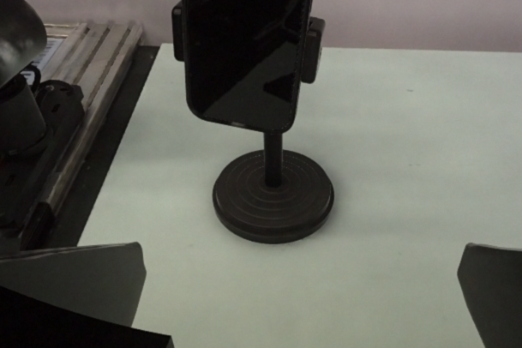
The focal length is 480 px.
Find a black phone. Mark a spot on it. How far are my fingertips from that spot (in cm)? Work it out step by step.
Where the fingertips would meet: at (302, 240), depth: about 12.4 cm
Black phone: at (230, 54), depth: about 29.7 cm
Forward = object depth - fingertip depth = 29.7 - 12.4 = 17.3 cm
Right of the fingertips: about -3.9 cm
Down from the fingertips: about -10.0 cm
Straight-line distance = sqrt(forward^2 + right^2 + down^2) = sqrt(17.3^2 + (-3.9)^2 + (-10.0)^2) = 20.4 cm
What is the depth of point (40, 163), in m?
0.44
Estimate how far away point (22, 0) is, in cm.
38.7
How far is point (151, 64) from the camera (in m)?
0.65
